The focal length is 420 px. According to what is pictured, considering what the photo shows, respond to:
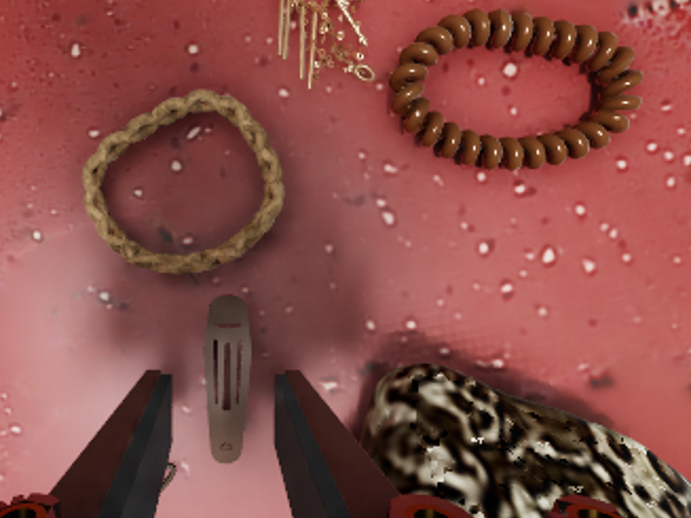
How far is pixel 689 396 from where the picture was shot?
0.567ft

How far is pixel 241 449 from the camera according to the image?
5.04 inches

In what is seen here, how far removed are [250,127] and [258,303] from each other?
0.05m

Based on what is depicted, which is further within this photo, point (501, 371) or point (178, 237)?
point (501, 371)

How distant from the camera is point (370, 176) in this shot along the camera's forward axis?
5.40 inches

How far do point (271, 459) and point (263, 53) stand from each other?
127 millimetres

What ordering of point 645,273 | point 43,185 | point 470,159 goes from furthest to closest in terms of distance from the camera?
1. point 645,273
2. point 470,159
3. point 43,185

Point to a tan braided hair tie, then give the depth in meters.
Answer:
(220,252), 0.117 meters

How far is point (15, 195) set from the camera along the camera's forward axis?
104 mm

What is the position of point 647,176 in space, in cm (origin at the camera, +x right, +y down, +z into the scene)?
(8.5, -2.6, 16.3)

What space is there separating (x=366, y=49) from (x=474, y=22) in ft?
0.10

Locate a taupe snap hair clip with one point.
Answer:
(222, 426)

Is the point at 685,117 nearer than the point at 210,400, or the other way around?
the point at 210,400

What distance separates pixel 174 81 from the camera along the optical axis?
11.7 cm

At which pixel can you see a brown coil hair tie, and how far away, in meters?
(537,149), 0.140 meters

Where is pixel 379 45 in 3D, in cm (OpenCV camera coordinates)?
(0.6, -6.5, 13.5)

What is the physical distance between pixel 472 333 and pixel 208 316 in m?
0.08

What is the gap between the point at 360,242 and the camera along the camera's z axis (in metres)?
0.14

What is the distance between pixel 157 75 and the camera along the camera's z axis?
0.377 ft

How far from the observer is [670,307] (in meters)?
0.17
